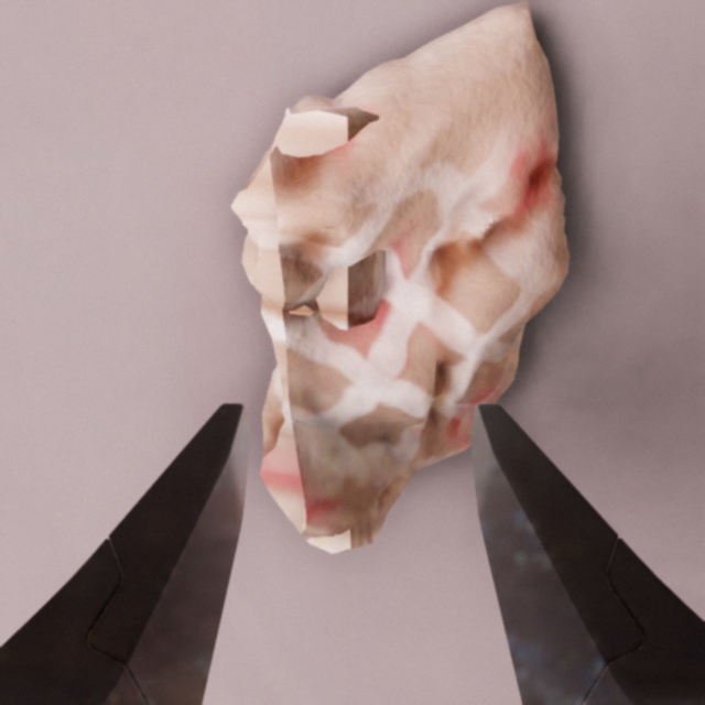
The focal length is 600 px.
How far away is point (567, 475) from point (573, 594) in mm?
106

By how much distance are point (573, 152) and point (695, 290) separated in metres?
0.05

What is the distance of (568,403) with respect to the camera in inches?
6.32

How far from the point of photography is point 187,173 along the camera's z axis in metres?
0.13

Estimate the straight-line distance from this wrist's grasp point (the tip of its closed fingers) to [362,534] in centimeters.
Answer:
4.2

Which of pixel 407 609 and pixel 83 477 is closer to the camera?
pixel 83 477

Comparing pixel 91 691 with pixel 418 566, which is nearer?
pixel 91 691

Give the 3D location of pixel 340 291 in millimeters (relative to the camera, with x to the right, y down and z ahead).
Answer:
(-2, -12, 114)

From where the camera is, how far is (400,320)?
0.12m

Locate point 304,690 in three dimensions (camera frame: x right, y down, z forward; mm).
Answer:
(-17, 122, 215)

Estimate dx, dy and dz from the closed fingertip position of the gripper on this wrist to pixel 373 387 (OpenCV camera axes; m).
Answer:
(0.003, -0.006, 0.003)

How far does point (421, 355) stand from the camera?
11.5 centimetres

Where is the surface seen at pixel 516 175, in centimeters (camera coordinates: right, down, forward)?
(3.0, -3.3, 11.0)

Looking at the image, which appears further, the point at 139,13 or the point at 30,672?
the point at 139,13

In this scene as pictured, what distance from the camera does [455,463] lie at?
0.17 metres

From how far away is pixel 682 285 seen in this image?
0.477ft

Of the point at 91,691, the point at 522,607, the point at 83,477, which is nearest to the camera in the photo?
the point at 91,691

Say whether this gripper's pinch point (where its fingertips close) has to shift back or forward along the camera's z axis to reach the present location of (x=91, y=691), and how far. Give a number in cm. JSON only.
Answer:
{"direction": "back", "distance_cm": 5.2}

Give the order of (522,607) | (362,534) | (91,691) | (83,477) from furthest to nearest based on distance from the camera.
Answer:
1. (83,477)
2. (362,534)
3. (522,607)
4. (91,691)

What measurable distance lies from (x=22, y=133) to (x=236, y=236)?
50 millimetres

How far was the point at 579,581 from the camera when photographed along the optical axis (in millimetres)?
73

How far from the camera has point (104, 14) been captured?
4.70 inches

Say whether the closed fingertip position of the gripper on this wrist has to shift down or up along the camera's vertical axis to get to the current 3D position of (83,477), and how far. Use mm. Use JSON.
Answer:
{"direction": "down", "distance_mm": 23}

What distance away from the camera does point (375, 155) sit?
0.328 ft

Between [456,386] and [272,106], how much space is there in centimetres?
7.0

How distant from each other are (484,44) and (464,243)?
3.5cm

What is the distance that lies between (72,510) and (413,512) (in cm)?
10.1
